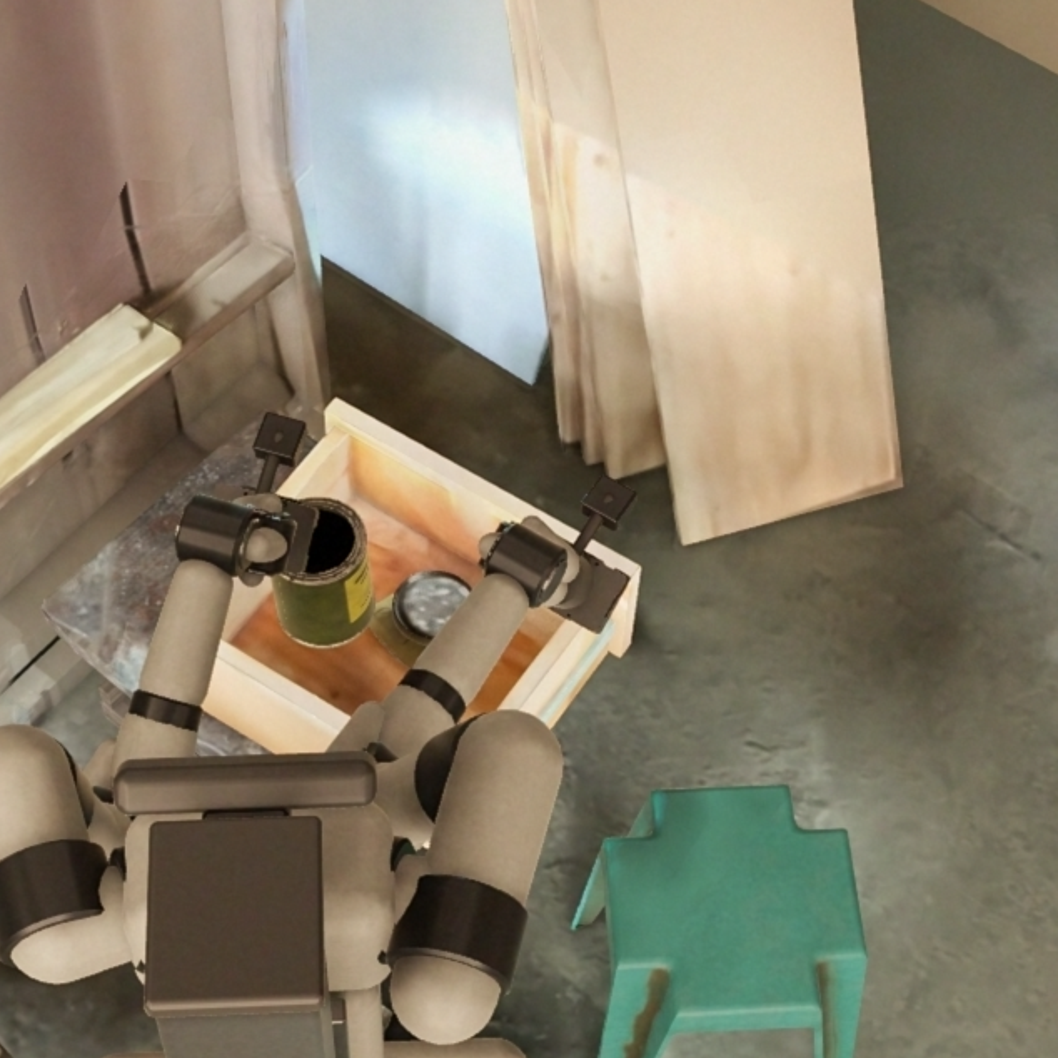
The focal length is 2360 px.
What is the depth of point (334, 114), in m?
3.196
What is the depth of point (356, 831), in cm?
173.2
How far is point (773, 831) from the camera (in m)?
2.497
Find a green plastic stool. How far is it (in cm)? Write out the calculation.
Pixel: (708, 940)
Edges: (611, 967), (867, 954)
Span in pixels = √((867 − 611)² + (967 − 954)²) = 256 px
Physical span ≈ 26.4 cm
Depth = focal length × physical span / span in pixels = 2360 × 26.4 / 256 = 243.4 cm
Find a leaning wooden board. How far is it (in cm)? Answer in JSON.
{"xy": [568, 274], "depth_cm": 298.6}
